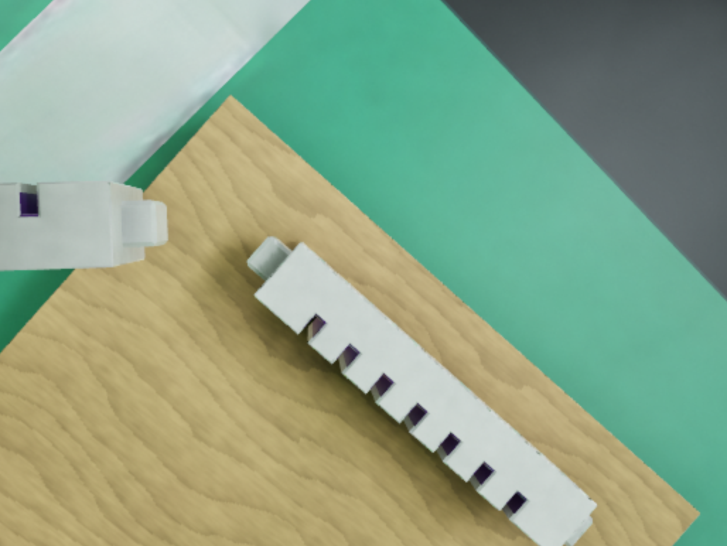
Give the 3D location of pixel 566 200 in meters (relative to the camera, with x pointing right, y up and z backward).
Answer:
(0.057, 0.020, -0.261)

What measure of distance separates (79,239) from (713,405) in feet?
0.626

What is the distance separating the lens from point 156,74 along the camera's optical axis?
253 mm

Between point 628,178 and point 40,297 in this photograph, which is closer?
point 40,297

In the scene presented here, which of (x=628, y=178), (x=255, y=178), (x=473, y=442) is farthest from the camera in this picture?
(x=628, y=178)

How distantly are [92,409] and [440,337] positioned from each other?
83 millimetres

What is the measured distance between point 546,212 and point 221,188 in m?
0.096

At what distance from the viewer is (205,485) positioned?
8.56 inches

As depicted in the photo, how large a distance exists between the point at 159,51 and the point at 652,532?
0.178 metres

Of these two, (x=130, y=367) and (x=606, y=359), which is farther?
(x=606, y=359)

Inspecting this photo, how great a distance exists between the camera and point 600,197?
261 mm

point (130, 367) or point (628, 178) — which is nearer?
point (130, 367)

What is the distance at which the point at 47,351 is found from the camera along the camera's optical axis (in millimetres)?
214

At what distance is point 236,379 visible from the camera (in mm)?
217

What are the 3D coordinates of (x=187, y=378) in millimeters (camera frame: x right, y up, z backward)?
(-41, -25, -216)

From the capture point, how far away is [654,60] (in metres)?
0.862

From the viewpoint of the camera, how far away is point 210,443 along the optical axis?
0.712 ft

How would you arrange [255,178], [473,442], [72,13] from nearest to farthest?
[473,442] < [255,178] < [72,13]

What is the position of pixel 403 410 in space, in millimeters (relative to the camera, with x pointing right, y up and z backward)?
(8, -27, -185)

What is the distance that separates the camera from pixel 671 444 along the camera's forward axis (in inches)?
10.43

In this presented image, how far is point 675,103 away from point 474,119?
67.0cm

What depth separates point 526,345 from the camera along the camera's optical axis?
26.1 cm

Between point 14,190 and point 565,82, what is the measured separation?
0.768m
